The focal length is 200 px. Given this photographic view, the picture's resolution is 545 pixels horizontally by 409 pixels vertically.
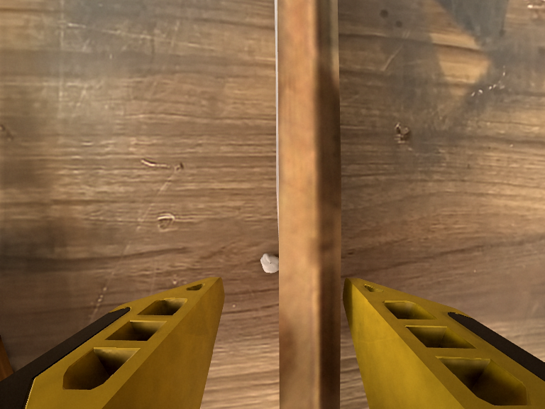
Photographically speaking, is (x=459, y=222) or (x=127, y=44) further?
(x=459, y=222)

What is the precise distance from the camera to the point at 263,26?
0.173 meters

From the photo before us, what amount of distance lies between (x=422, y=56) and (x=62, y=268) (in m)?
0.361

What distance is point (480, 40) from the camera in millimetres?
195

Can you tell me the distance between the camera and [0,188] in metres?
0.154

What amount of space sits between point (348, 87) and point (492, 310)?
0.258 m

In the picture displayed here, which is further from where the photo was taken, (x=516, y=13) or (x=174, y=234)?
(x=516, y=13)

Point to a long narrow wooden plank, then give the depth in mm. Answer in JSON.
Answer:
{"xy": [304, 335], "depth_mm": 73}

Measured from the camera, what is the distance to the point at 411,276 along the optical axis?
7.50 inches

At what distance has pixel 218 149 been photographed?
171mm

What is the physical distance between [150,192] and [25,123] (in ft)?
0.343

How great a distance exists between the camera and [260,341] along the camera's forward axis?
0.579ft

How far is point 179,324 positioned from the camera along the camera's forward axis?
57 millimetres

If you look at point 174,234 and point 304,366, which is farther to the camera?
point 174,234

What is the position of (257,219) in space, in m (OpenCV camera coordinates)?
(-0.013, 0.013, 0.175)

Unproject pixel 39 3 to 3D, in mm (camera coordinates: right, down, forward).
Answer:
(-179, -154, 155)

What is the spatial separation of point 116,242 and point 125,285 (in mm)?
36

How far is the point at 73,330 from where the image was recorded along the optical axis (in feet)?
0.527
